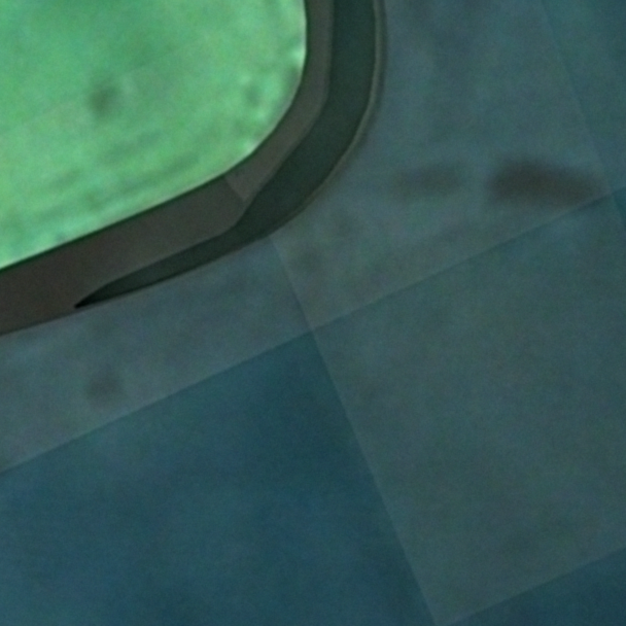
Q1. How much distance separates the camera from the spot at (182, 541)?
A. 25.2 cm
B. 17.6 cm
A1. A.

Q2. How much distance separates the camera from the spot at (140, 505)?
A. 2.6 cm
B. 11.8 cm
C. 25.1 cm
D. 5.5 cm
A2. C.

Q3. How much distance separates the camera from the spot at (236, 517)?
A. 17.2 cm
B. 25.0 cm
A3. B.

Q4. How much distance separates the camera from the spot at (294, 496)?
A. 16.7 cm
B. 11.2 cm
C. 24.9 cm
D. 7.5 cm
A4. C.

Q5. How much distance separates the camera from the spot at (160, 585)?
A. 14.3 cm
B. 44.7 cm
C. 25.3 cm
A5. C.

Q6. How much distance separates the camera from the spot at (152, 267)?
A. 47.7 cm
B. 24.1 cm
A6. B.

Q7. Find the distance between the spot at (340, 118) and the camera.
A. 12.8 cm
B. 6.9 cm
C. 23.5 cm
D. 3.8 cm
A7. C.

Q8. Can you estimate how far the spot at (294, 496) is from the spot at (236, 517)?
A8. 1.0 cm

